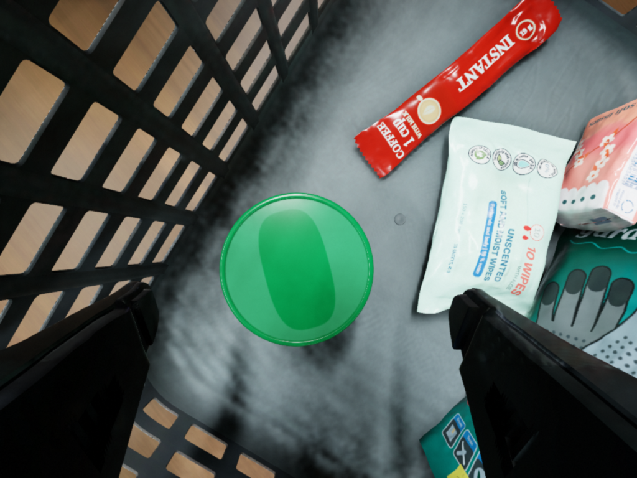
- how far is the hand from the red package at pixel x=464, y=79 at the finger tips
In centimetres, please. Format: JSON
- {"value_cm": 19.1}
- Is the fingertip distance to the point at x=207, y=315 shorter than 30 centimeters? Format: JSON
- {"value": true}
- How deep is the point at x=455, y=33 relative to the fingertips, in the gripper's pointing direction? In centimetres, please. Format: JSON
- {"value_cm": 19.1}
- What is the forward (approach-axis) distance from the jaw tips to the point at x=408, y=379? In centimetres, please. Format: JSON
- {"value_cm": 5.7}
